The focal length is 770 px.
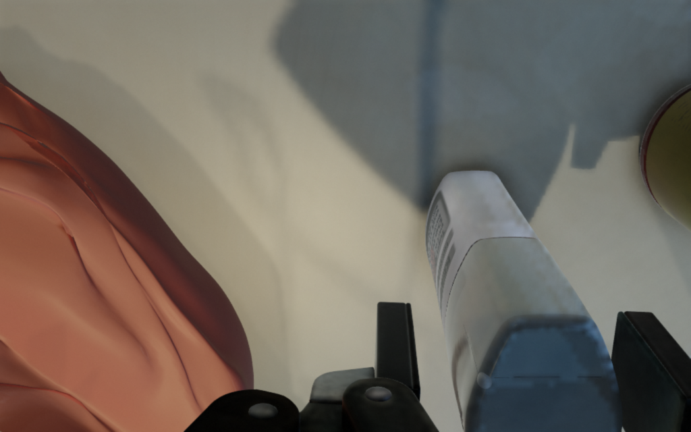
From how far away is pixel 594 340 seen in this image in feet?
0.458

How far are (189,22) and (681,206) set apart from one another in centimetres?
15.7

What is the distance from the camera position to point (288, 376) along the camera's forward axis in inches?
10.94

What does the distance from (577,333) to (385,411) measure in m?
0.043

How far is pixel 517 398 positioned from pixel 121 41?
6.72 inches

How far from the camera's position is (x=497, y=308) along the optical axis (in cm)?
14.8

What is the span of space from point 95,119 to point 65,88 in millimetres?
14

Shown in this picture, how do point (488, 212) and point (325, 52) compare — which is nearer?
point (488, 212)

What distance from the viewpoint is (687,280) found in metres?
0.262

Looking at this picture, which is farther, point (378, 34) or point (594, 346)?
point (378, 34)

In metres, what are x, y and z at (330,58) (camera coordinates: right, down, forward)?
(-0.005, -0.050, 0.245)

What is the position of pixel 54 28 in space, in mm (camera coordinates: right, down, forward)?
(-92, -60, 245)

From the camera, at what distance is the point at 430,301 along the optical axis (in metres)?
0.268

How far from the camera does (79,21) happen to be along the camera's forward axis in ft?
0.800

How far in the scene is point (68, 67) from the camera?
9.78 inches

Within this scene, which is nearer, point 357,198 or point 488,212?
point 488,212

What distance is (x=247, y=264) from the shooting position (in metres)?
0.266
